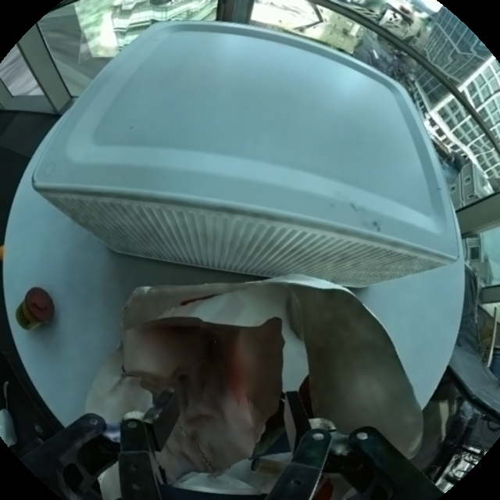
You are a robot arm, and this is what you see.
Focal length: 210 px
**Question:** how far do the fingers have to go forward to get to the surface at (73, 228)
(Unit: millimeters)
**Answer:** 109 mm.

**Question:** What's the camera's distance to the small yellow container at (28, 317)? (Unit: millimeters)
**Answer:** 157 mm.

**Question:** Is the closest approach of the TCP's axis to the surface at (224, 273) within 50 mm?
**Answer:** No.

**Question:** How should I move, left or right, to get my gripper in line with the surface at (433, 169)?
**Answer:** Right.

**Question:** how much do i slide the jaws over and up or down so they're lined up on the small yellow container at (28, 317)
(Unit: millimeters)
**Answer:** Left: 268 mm, up: 12 mm.

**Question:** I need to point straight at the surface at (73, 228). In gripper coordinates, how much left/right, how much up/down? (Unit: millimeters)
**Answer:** Left: 238 mm, up: 132 mm.

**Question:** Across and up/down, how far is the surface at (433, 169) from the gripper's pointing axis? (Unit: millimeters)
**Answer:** Right: 196 mm, up: 178 mm.

